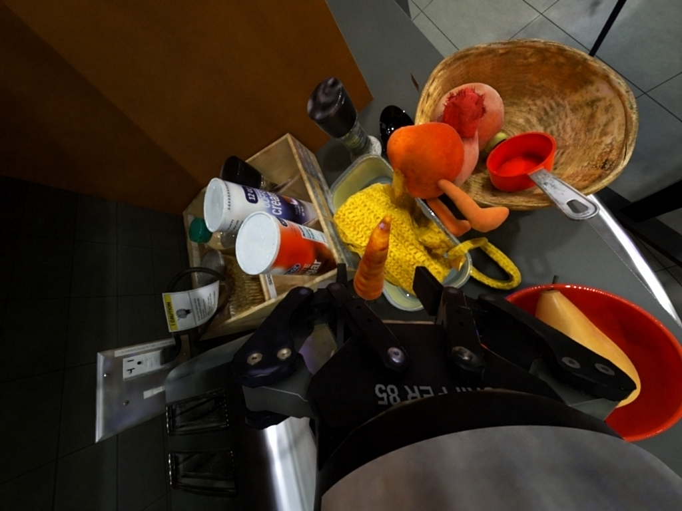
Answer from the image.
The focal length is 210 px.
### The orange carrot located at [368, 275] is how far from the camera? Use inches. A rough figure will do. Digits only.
8

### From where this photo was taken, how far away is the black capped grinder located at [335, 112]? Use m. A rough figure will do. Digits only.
0.27

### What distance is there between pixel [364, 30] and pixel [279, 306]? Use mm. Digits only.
606

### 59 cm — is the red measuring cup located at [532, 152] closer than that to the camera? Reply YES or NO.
YES

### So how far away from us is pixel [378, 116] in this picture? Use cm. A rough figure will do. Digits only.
39

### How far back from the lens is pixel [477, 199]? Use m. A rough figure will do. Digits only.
0.25

